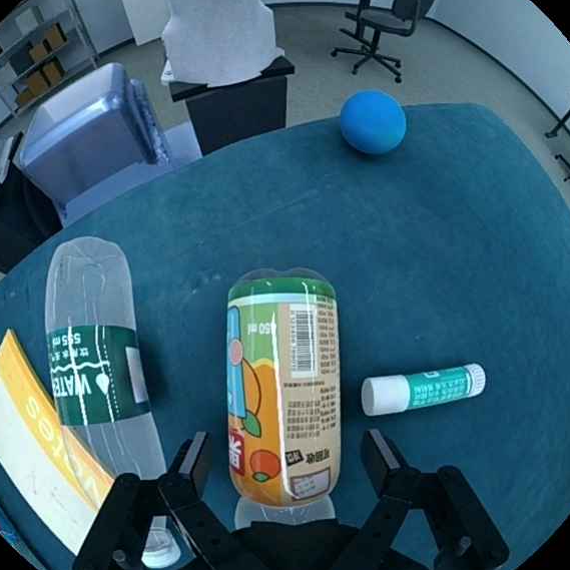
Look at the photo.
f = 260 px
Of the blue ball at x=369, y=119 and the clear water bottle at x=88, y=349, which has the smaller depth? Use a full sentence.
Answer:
Between the blue ball at x=369, y=119 and the clear water bottle at x=88, y=349, the lens is nearest to the clear water bottle.
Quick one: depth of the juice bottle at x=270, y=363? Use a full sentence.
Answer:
The juice bottle at x=270, y=363 is at a depth of 0.111 m.
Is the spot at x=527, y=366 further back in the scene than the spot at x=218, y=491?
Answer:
Yep
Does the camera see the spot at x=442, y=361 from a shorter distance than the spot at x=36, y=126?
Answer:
Yep
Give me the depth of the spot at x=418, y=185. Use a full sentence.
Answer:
The camera is separated from the spot at x=418, y=185 by 0.218 m.
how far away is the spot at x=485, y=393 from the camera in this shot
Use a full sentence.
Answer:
The spot at x=485, y=393 sits 0.162 m from the camera.
